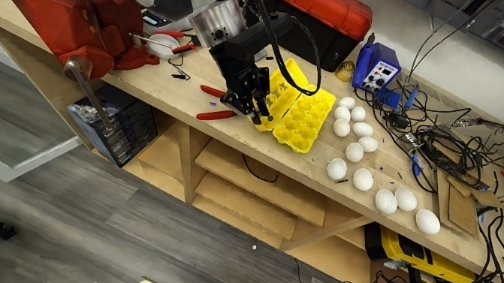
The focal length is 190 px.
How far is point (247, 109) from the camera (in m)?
0.402
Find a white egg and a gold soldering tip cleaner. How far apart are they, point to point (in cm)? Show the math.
White egg: pixel (407, 198), depth ~ 48.1 cm
Gold soldering tip cleaner: pixel (345, 71), depth ~ 77.0 cm
Offset in the image plane ~ 43.7 cm
Depth offset = 77.0 - 48.1 = 28.9 cm
Distance = sqrt(offset in the image plane**2 + depth offset**2) = sqrt(43.7**2 + 28.9**2) = 52.4 cm
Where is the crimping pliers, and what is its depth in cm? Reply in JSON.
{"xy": [179, 49], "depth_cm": 55.5}
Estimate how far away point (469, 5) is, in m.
0.693
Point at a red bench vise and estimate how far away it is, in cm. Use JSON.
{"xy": [97, 25], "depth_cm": 38.5}
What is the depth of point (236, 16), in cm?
30.9
